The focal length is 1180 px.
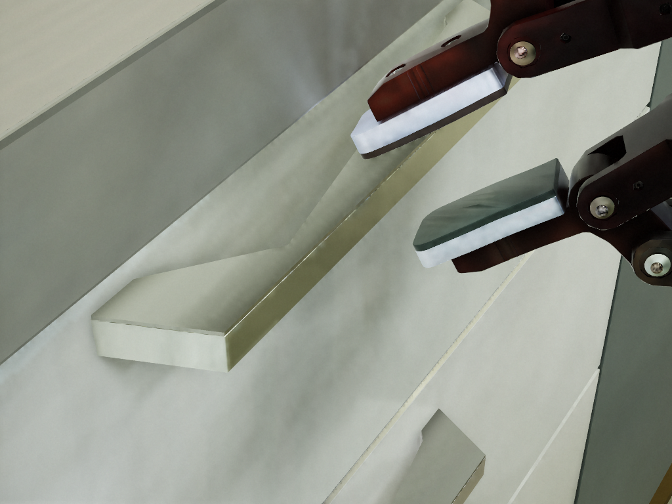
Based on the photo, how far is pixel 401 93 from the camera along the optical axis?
0.268 meters

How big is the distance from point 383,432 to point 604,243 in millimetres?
239

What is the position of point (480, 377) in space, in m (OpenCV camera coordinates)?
(0.064, 0.055, 0.519)

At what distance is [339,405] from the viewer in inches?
15.47

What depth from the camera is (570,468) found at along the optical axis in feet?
2.500

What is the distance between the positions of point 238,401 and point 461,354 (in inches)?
6.86

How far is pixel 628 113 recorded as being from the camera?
0.581 meters

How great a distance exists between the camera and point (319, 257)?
0.275m

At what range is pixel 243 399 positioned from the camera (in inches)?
13.02

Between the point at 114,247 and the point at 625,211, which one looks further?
the point at 625,211

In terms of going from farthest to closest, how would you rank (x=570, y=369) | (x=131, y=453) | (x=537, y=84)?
(x=570, y=369) → (x=537, y=84) → (x=131, y=453)

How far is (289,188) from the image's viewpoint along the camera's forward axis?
1.019 ft

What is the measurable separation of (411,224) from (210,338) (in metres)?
0.153

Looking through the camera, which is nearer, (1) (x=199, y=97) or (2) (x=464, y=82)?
(1) (x=199, y=97)

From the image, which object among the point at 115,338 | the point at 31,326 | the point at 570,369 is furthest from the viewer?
the point at 570,369

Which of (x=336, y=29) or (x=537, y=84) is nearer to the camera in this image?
(x=336, y=29)

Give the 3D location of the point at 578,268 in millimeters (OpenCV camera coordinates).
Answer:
(123, 8, 600)

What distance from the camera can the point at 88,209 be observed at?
0.205 m

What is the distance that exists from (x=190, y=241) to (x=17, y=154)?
0.096 m

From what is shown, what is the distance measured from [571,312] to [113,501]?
0.377 metres

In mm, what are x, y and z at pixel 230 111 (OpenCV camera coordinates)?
(-21, -28, 232)

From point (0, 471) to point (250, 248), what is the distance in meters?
0.088

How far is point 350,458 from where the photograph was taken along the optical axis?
1.375 ft
